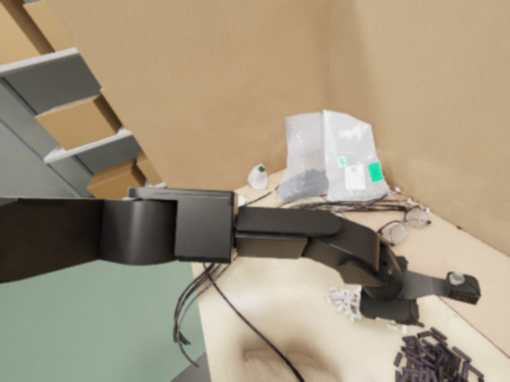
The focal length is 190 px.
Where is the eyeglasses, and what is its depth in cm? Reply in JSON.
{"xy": [415, 217], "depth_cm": 45.8}
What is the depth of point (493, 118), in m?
0.32
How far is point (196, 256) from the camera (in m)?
0.26
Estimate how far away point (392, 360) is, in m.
0.31
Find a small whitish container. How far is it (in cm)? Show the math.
Position in the image: (254, 180)
Edges: (255, 167), (259, 189)
Apparent size = sqrt((259 - 255)**2 + (189 - 167)**2) = 22 px
Real size ~ 8.4 cm
Distance = focal length * real size / apparent size = 190 * 8.4 / 22 = 72.5 cm
